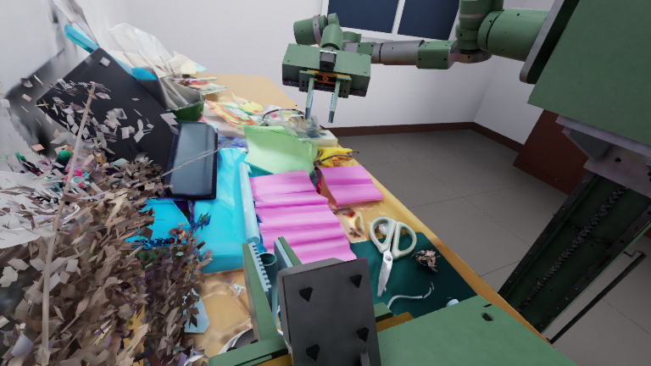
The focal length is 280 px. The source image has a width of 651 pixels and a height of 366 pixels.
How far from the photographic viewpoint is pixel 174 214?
427mm

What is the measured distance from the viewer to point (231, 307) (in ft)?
1.172

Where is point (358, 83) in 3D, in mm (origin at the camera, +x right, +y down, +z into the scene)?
(59, -176, 489)

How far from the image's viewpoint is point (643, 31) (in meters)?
0.376

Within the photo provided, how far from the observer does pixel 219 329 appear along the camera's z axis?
0.333 m

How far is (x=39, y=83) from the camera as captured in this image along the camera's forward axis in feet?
1.500

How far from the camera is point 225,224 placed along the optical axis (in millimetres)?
434

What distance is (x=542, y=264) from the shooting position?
0.781m

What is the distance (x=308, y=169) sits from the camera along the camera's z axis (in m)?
0.630

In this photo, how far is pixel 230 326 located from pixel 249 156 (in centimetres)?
35.1

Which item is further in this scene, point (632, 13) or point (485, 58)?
point (485, 58)

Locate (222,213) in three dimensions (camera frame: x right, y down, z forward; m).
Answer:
(-0.168, 0.049, 0.451)

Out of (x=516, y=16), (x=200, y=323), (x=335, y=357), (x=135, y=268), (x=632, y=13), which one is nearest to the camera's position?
(x=335, y=357)

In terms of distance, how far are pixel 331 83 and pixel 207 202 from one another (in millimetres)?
295

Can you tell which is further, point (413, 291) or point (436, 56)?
point (436, 56)

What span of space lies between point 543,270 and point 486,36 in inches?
25.64

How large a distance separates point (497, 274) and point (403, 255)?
135.2 cm
